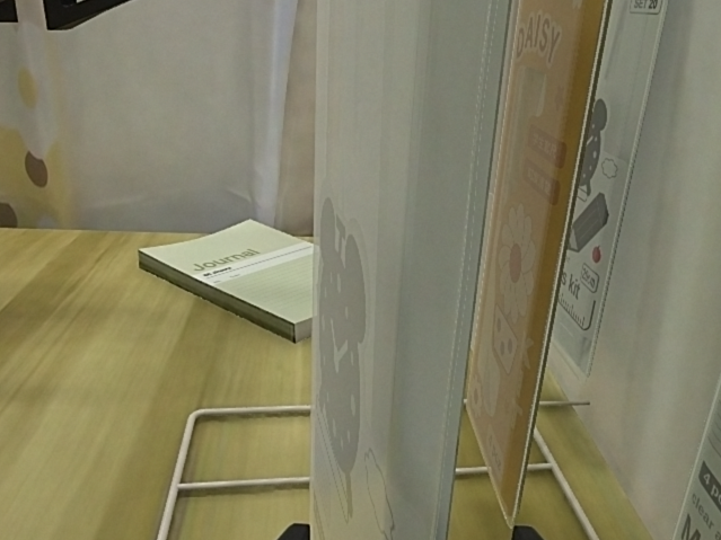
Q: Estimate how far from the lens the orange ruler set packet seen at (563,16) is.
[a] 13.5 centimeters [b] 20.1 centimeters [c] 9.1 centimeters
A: [b] 20.1 centimeters
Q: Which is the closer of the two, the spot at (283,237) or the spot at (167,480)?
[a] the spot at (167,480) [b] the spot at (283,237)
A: [a] the spot at (167,480)
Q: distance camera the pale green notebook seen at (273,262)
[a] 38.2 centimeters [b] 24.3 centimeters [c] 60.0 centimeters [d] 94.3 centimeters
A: [c] 60.0 centimeters
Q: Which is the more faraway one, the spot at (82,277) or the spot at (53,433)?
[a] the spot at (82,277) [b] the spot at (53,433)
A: [a] the spot at (82,277)
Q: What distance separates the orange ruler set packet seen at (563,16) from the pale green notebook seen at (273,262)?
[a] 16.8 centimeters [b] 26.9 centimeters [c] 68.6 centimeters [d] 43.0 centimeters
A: [d] 43.0 centimeters
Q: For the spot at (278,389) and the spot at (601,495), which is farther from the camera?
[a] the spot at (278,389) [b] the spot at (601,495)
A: [a] the spot at (278,389)
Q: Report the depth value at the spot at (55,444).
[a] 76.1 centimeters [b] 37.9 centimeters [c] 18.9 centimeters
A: [b] 37.9 centimeters
